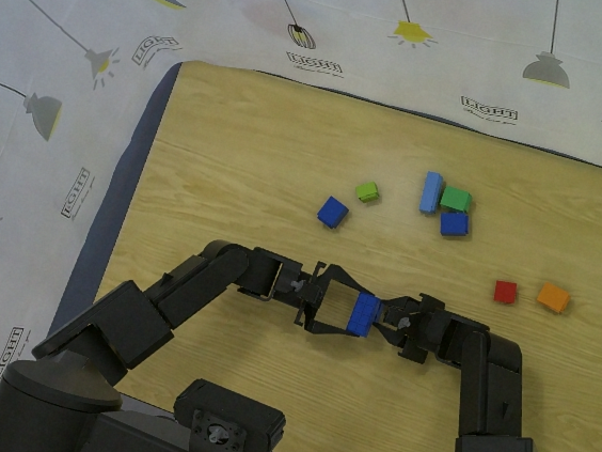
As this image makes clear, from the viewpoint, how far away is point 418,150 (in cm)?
147.7

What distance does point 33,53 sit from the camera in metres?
1.265

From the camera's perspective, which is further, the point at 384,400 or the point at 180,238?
the point at 180,238

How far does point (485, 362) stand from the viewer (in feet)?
4.015

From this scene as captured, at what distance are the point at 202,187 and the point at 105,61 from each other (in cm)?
27.0

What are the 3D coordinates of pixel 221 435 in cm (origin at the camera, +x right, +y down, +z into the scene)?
(-6.8, 17.9, 77.1)

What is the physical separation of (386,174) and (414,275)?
17.4 cm

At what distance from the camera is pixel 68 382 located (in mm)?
914

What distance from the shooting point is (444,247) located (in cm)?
144.0

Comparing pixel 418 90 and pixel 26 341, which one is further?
pixel 26 341

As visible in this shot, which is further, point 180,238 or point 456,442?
point 180,238

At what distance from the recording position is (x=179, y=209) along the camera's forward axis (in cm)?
156.1

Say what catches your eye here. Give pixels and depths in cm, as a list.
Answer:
- orange brick (550, 300): 135.5 cm
- blue toy brick (361, 314): 136.8 cm
- light blue brick (428, 203): 142.6 cm

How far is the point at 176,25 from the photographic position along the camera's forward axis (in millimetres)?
1424

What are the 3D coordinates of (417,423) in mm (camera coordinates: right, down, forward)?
(183, 310, 1402)

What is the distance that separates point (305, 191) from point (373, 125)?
158mm

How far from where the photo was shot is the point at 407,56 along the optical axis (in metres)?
1.260

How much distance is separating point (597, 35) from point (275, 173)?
0.650 m
